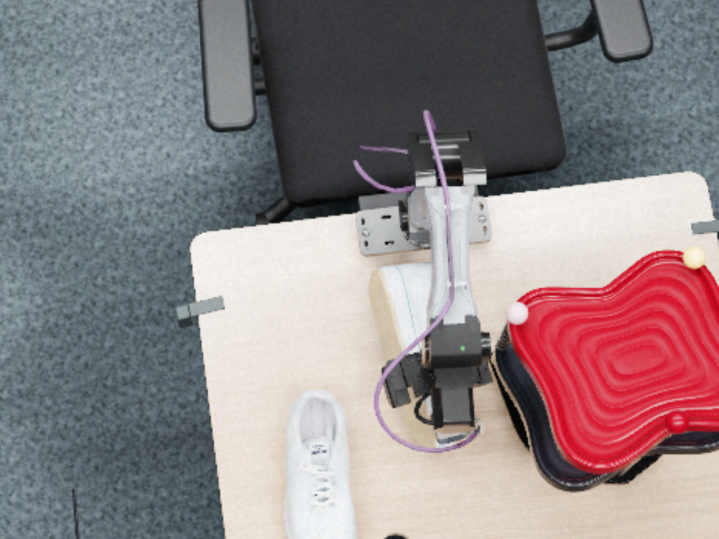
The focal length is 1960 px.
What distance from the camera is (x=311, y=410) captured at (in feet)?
9.408

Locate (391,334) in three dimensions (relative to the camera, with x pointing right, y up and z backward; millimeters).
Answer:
(47, -95, -2856)

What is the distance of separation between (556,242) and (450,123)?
32.1 cm

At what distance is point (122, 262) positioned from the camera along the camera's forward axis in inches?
140.09

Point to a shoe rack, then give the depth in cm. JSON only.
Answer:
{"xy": [670, 347], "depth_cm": 256.6}

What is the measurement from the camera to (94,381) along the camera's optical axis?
11.481 ft

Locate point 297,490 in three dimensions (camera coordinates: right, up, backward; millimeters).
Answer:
(-87, -314, -2785)

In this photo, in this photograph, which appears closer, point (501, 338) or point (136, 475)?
point (501, 338)

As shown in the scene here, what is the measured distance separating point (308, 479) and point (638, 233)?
2.098 feet

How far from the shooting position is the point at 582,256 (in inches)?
116.94

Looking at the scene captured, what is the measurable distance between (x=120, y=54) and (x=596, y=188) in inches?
42.59

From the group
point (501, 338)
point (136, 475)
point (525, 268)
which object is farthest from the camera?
point (136, 475)

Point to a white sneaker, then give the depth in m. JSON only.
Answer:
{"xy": [327, 533], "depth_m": 2.783}

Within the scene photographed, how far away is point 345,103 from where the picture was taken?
3.184 meters

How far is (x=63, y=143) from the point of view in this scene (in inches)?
142.23

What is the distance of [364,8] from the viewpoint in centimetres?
322.8

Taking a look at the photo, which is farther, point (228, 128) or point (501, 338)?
point (228, 128)

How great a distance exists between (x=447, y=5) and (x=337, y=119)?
0.268 m

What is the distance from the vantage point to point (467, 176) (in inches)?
98.65
